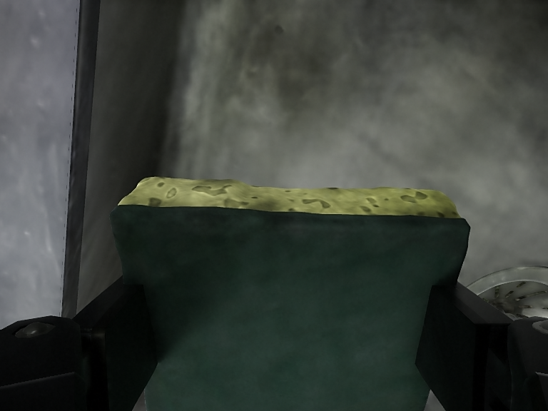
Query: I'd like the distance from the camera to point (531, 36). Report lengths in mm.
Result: It's 229 millimetres away.
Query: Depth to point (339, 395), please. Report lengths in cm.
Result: That's 10.4 centimetres.
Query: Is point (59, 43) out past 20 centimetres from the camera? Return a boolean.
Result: false
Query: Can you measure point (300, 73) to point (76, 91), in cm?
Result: Looks like 15.6 centimetres.
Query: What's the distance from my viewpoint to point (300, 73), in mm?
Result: Around 238 millimetres.
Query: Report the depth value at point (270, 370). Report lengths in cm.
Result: Close to 10.1 centimetres.
